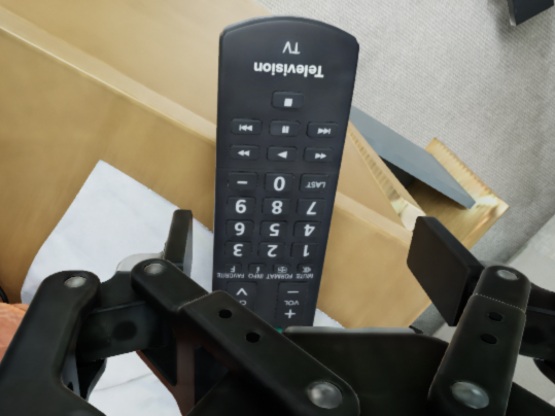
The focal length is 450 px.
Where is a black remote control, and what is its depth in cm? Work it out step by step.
Location: (299, 134)
Edges: (215, 163), (337, 180)
Size in the image = sqrt((337 - 215)**2 + (180 - 163)**2) = 123 px
Actual size ~ 4.9 cm
Depth = focal length * actual size / size in the image = 450 * 4.9 / 123 = 17.9 cm
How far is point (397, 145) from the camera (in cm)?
58.5
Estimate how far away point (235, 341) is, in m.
0.087
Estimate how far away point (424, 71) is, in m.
0.951
